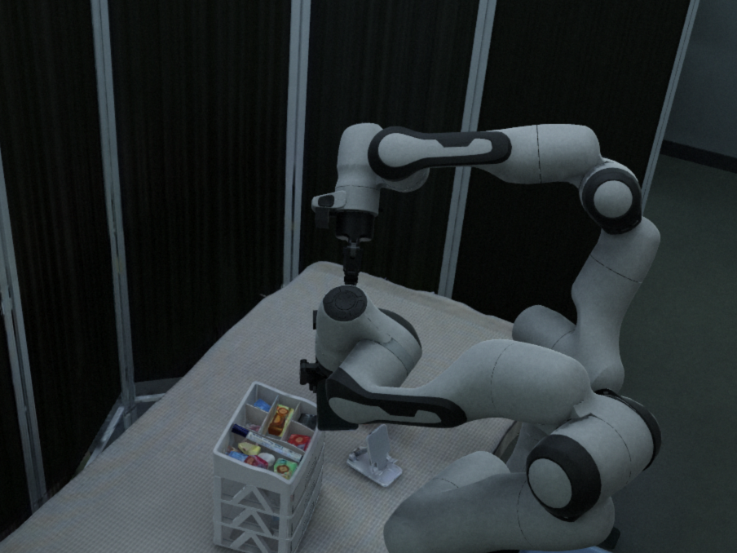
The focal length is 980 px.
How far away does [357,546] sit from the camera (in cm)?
191.7

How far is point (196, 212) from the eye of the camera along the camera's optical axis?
283.7 cm

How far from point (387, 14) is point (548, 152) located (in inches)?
42.59

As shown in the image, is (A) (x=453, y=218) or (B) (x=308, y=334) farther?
(A) (x=453, y=218)

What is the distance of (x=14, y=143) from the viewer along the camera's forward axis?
7.161ft

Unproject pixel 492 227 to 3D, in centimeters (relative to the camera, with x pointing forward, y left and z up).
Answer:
(321.6, -40.7, 15.9)

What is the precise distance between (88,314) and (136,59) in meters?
0.72

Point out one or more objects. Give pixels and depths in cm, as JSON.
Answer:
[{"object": "white organizer", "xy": [278, 514], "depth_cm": 180.1}, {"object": "white phone stand", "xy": [361, 457], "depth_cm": 211.0}]

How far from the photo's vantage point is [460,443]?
218.5 centimetres

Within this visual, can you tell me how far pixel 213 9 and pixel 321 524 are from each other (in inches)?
53.09

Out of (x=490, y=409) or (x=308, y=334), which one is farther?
(x=308, y=334)

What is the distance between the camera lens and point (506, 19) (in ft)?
9.32

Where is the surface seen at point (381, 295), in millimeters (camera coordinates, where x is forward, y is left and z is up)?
(2641, -34, -52)

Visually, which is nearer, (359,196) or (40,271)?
(359,196)

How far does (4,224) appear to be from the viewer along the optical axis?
2.20 m

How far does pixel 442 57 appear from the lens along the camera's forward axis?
2.87m

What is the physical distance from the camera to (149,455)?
2075mm

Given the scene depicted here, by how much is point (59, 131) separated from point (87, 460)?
1110mm
